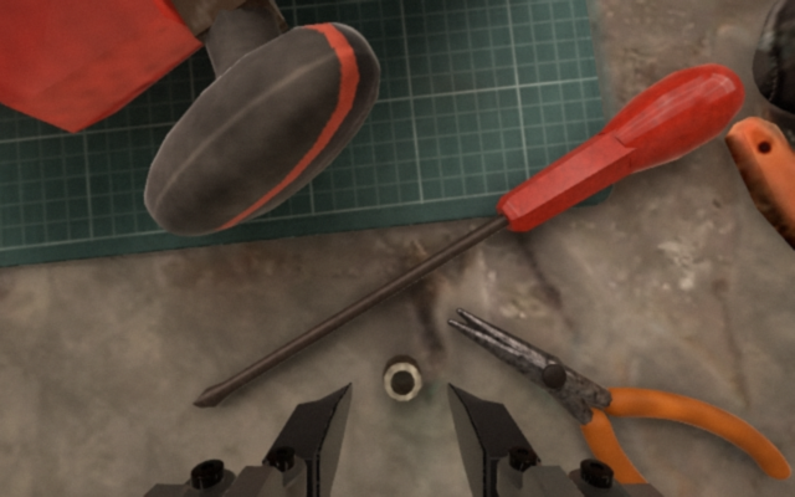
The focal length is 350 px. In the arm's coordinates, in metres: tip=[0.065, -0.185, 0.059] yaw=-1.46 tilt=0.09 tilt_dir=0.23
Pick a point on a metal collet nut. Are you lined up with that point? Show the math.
Metal collet nut: at (415, 388)
Going straight down, the gripper lands at: (400, 368)
Gap right in the image: about 0.008 m
Gap up in the image: about -0.005 m
Image right, in the arm's axes = (cos(yaw), sin(yaw)) = (cos(-1.46), sin(-1.46)) = (0.111, -0.994)
Image up, in the arm's axes = (-sin(yaw), cos(yaw)) = (0.994, 0.111)
Move = gap right * image right + gap up * image up = 0.008 * (0.111, -0.994) + (-0.005) * (0.994, 0.111) = (-0.004, -0.009) m
New position = tip + move = (0.065, -0.185) + (-0.004, -0.009) = (0.061, -0.194) m
Distance to move = sqrt((-0.004)^2 + (-0.009)^2) = 0.010 m
Lined up (within 0.02 m)? 0.010 < 0.02, so yes
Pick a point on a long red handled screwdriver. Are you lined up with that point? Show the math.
Long red handled screwdriver: at (686, 98)
Going straight down, the gripper lands at: (400, 368)
Gap right in the image: about 0.117 m
Gap up in the image: about 0.117 m
Image right, in the arm's axes = (cos(yaw), sin(yaw)) = (cos(-1.46), sin(-1.46)) = (0.111, -0.994)
Image up, in the arm's axes = (-sin(yaw), cos(yaw)) = (0.994, 0.111)
Move = gap right * image right + gap up * image up = 0.117 * (0.111, -0.994) + 0.117 * (0.994, 0.111) = (0.129, -0.103) m
New position = tip + move = (0.065, -0.185) + (0.129, -0.103) = (0.194, -0.288) m
Distance to move = sqrt(0.129^2 + (-0.103)^2) = 0.165 m
Lined up (within 0.02 m)? 0.165 >= 0.02, so no
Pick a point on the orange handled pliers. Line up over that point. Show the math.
Orange handled pliers: at (564, 385)
Going straight down, the gripper lands at: (400, 368)
Gap right in the image: about 0.073 m
Gap up in the image: about -0.003 m
Image right, in the arm's axes = (cos(yaw), sin(yaw)) = (cos(-1.46), sin(-1.46)) = (0.111, -0.994)
Image up, in the arm's axes = (-sin(yaw), cos(yaw)) = (0.994, 0.111)
Move = gap right * image right + gap up * image up = 0.073 * (0.111, -0.994) + (-0.003) * (0.994, 0.111) = (0.005, -0.073) m
New position = tip + move = (0.065, -0.185) + (0.005, -0.073) = (0.070, -0.258) m
Distance to move = sqrt(0.005^2 + (-0.073)^2) = 0.073 m
Already lined up (within 0.02 m)? 0.073 >= 0.02, so no
